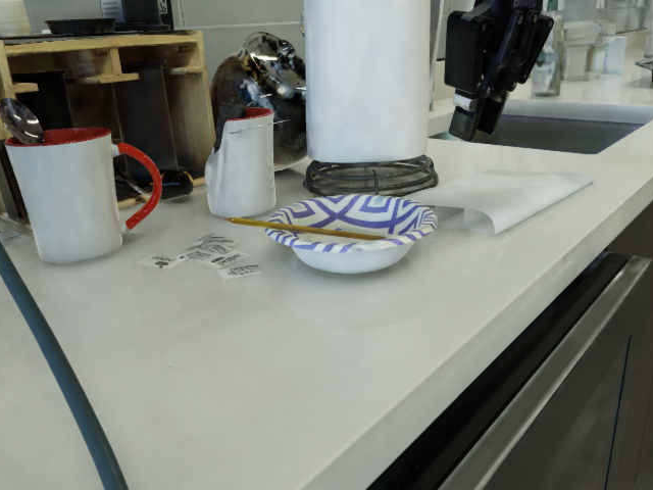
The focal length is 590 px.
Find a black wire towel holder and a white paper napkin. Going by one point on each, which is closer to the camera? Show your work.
Black wire towel holder: at (425, 165), depth ≈ 72.0 cm
White paper napkin: at (467, 206), depth ≈ 58.7 cm
Comparison: 58.7 < 72.0
Closer: white paper napkin
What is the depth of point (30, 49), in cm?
59.0
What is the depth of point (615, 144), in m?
0.933
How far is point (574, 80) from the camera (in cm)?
176.4
